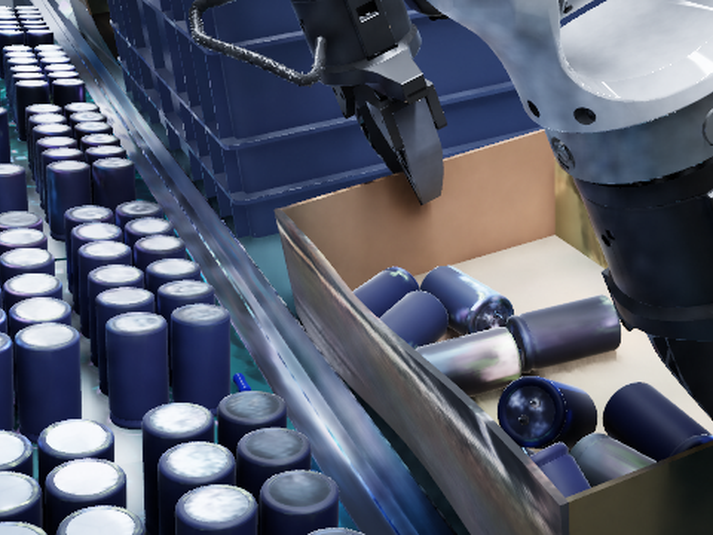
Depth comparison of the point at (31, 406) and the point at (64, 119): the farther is the point at (64, 119).
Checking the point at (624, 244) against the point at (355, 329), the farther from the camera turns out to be the point at (355, 329).
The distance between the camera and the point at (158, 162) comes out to 115.8 cm.
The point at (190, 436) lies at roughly 53.1 cm from the camera.
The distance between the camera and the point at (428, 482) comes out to 58.0 cm.
